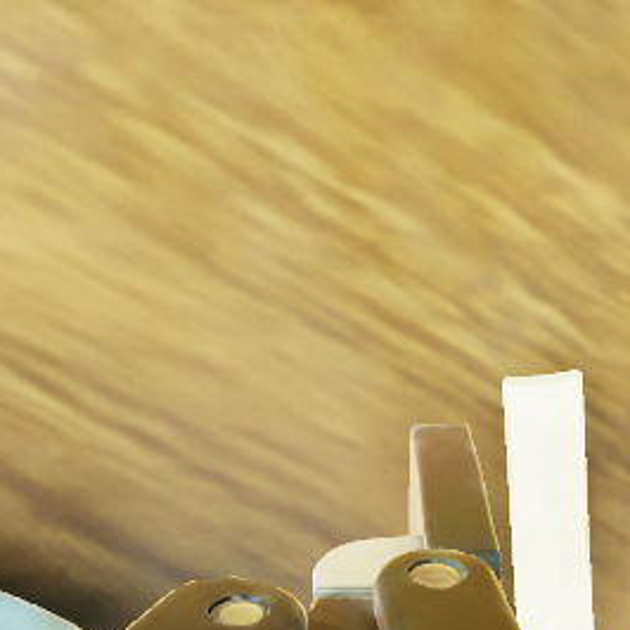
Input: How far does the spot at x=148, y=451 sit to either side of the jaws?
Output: left: 5.4 centimetres
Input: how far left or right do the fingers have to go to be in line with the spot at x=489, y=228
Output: left: 0.8 centimetres
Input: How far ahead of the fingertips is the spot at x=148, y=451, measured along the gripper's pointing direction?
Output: 1.7 centimetres
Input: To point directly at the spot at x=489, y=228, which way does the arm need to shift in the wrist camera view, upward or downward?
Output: up
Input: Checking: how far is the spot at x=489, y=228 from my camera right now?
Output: 16.7 centimetres
